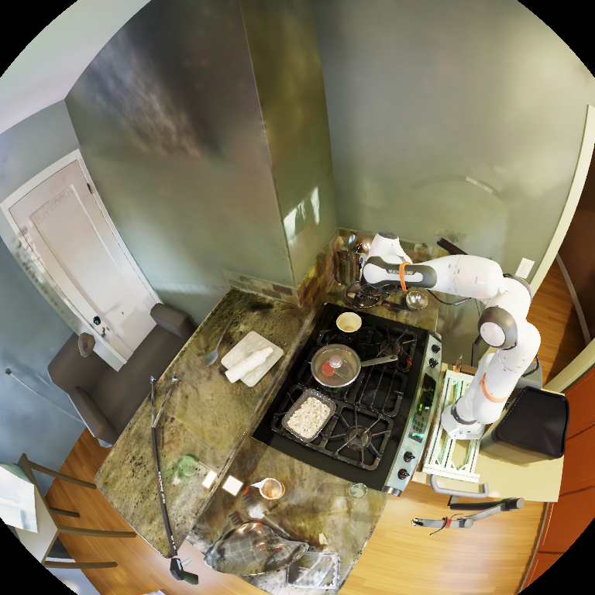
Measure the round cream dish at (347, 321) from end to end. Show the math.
True size ≈ 11.6 cm
Edge pixels: (336, 323), (361, 323)
Apparent size = 361 − 336 = 25 px
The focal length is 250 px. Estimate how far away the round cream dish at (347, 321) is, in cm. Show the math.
Depth = focal length × true size ÷ apparent size = 250 × 11.6 ÷ 25 = 116.0 cm
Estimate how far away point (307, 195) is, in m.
0.969
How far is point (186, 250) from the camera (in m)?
1.295
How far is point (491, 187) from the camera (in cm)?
80.8
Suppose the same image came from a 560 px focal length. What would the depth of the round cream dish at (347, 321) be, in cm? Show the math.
Depth = focal length × true size ÷ apparent size = 560 × 11.6 ÷ 25 = 259.8 cm
